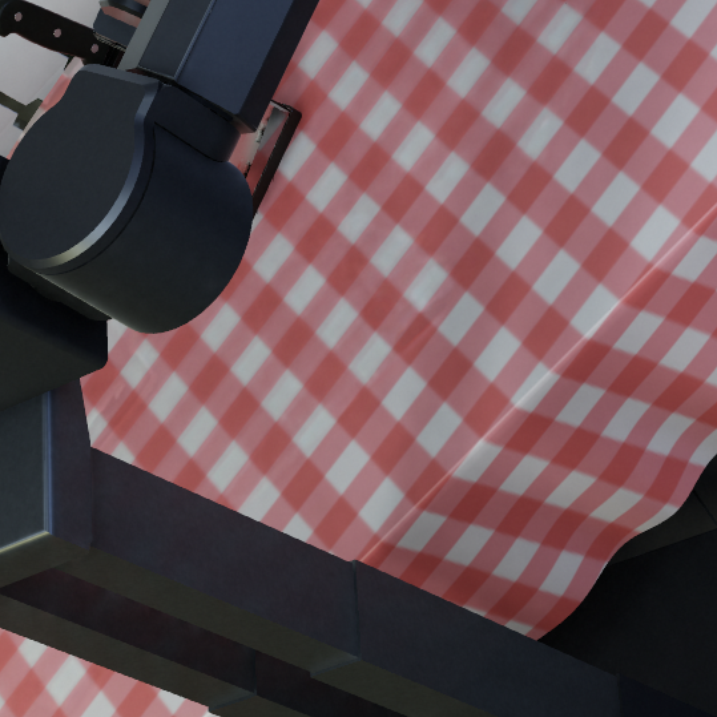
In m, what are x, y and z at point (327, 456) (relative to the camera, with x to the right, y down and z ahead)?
(-0.024, 0.078, 2.592)

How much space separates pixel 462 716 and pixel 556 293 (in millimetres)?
338

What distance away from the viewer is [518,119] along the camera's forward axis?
2581 millimetres

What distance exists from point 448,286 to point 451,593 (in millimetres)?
244

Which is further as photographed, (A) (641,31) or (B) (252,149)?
(B) (252,149)

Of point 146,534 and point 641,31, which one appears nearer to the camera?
point 146,534

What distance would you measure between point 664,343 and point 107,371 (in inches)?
20.76

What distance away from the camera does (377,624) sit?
2.300 m

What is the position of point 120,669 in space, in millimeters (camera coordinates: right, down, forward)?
(-164, 215, 2269)

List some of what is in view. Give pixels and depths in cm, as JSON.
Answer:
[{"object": "cleaver", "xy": [80, 40], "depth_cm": 257.1}]

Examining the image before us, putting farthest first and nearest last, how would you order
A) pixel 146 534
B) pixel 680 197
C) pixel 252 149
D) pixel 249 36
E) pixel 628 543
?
pixel 628 543 → pixel 252 149 → pixel 680 197 → pixel 146 534 → pixel 249 36

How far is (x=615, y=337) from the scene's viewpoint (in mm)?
2477

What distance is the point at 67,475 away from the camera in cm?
206.3

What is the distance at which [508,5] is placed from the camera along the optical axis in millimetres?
2628

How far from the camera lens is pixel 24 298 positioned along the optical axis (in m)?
2.000

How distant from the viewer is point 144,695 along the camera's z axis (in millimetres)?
2633

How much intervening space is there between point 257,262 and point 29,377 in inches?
26.64

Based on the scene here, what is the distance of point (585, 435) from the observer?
2.539 meters
